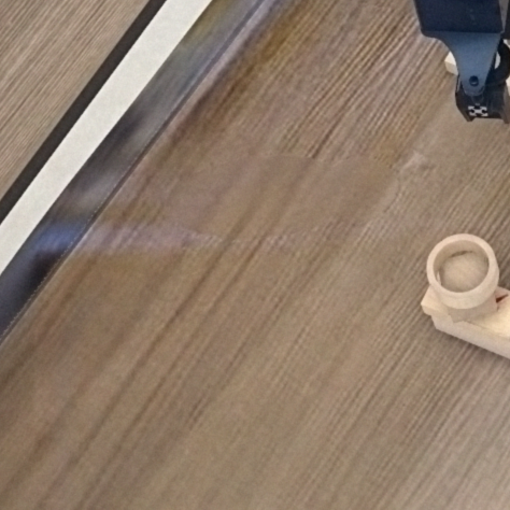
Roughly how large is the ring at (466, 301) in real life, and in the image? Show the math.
Actual size: about 4.4 cm
Edge pixels: (450, 235), (474, 306)
Size in the image = sqrt((474 - 450)^2 + (306 - 235)^2) = 75 px
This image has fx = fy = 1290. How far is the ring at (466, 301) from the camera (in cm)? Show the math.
Distance = focal length * actual size / size in the image = 1290 * 4.4 / 75 = 75.7 cm
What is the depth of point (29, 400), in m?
0.870
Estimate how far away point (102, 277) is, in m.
0.901
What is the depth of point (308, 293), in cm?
86.3
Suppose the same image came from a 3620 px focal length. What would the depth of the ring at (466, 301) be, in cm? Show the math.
Distance = focal length * actual size / size in the image = 3620 * 4.4 / 75 = 212.4 cm
